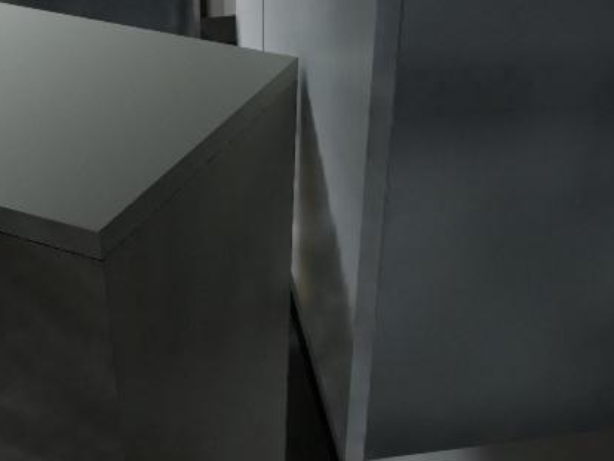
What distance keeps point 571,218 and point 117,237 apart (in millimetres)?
381

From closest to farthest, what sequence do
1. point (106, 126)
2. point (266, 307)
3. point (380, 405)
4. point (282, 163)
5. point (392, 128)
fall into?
point (392, 128) → point (106, 126) → point (380, 405) → point (282, 163) → point (266, 307)

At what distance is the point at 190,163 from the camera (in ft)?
2.35

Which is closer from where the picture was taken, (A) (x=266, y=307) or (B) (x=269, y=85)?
(B) (x=269, y=85)

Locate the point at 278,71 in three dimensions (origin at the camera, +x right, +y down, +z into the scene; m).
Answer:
(-0.030, -0.164, 0.866)

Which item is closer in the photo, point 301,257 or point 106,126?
point 106,126

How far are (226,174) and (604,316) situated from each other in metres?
0.38

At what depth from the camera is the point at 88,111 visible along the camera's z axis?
769mm

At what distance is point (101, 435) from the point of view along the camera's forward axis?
72.7cm

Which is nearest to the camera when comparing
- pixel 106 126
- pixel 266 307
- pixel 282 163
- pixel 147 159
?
pixel 147 159

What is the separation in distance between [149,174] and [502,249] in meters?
0.31

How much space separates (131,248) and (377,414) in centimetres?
30.2

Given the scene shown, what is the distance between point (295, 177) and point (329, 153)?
22.2 cm

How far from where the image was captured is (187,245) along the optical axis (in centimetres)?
75.1

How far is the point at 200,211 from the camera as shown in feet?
2.50

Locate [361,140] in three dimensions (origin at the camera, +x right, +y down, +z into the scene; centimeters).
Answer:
(4.3, -7.2, 66.2)

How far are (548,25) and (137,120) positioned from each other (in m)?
0.36

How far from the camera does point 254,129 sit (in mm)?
835

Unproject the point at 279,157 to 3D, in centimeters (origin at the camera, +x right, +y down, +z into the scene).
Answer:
(-3.0, -8.0, 92.2)

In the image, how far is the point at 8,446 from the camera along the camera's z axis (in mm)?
792

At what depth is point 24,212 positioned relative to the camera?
0.62 metres

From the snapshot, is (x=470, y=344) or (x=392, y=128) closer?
(x=392, y=128)

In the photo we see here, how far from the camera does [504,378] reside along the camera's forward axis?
32.00 inches
